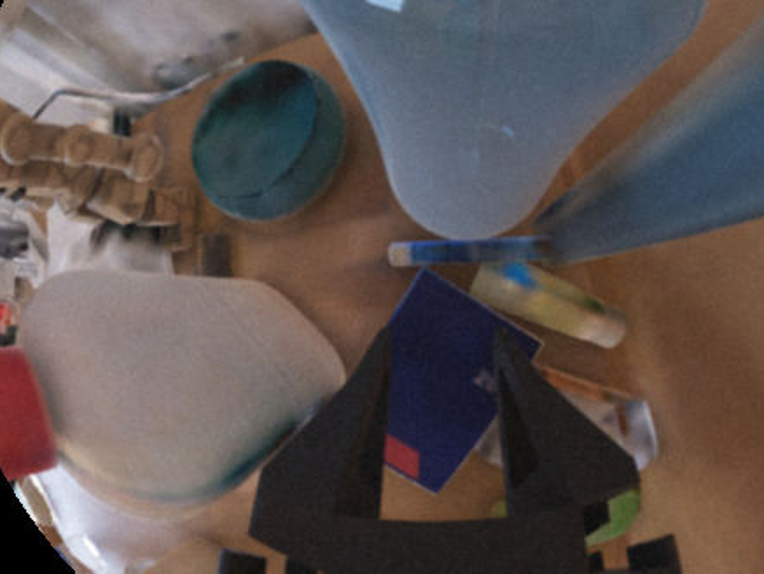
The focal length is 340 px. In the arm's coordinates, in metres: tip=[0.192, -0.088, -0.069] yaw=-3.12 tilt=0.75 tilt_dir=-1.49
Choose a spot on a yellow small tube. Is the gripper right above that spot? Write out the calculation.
Yellow small tube: at (555, 307)
Spot straight below the gripper: (443, 333)
Gap right in the picture ≈ 0.049 m
Gap up in the picture ≈ 0.010 m
Picture right, in the arm's axes = (cos(yaw), sin(yaw)) = (cos(-3.12), sin(-3.12)) = (-1.000, -0.022)
Picture up, in the arm's axes = (-sin(yaw), cos(yaw)) = (0.022, -1.000)
Move = gap right · picture right + gap up · picture up = 0.049 · (-1.000, -0.022) + 0.010 · (0.022, -1.000) = (-0.049, -0.011) m
Target = tip + move = (0.192, -0.088) + (-0.049, -0.011) = (0.143, -0.099) m
Length of the move = √((-0.049)² + (-0.011)²) = 0.050 m
Lined up (within 0.02 m)? 0.050 ≥ 0.02, so no
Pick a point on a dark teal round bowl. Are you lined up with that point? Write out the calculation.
Dark teal round bowl: at (319, 181)
Spot straight below the gripper: (443, 333)
Gap right in the picture ≈ -0.060 m
Gap up in the picture ≈ 0.070 m
Picture right, in the arm's axes = (cos(yaw), sin(yaw)) = (cos(-3.12), sin(-3.12)) = (-1.000, -0.022)
Picture up, in the arm's axes = (-sin(yaw), cos(yaw)) = (0.022, -1.000)
Move = gap right · picture right + gap up · picture up = -0.060 · (-1.000, -0.022) + 0.070 · (0.022, -1.000) = (0.062, -0.069) m
Target = tip + move = (0.192, -0.088) + (0.062, -0.069) = (0.254, -0.157) m
Length of the move = √(0.062² + (-0.069)²) = 0.093 m
Lined up (within 0.02 m)? 0.093 ≥ 0.02, so no
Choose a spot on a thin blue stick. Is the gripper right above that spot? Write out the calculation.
Thin blue stick: at (399, 252)
Spot straight below the gripper: (443, 333)
Gap right in the picture ≈ -0.020 m
Gap up in the picture ≈ 0.034 m
Picture right, in the arm's axes = (cos(yaw), sin(yaw)) = (cos(-3.12), sin(-3.12)) = (-1.000, -0.022)
Picture up, in the arm's axes = (-sin(yaw), cos(yaw)) = (0.022, -1.000)
Move = gap right · picture right + gap up · picture up = -0.020 · (-1.000, -0.022) + 0.034 · (0.022, -1.000) = (0.021, -0.034) m
Target = tip + move = (0.192, -0.088) + (0.021, -0.034) = (0.213, -0.122) m
Length of the move = √(0.021² + (-0.034)²) = 0.040 m
Lined up (within 0.02 m)? 0.040 ≥ 0.02, so no
